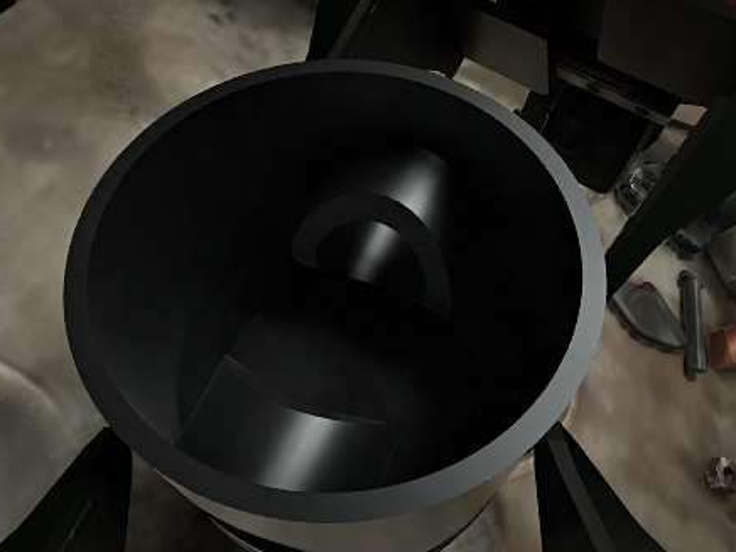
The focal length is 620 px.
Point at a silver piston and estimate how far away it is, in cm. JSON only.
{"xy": [426, 237], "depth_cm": 15.7}
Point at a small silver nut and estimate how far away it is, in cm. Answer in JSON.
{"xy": [725, 475], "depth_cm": 29.6}
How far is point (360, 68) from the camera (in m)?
0.150
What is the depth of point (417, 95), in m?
0.151
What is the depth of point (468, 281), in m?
0.196
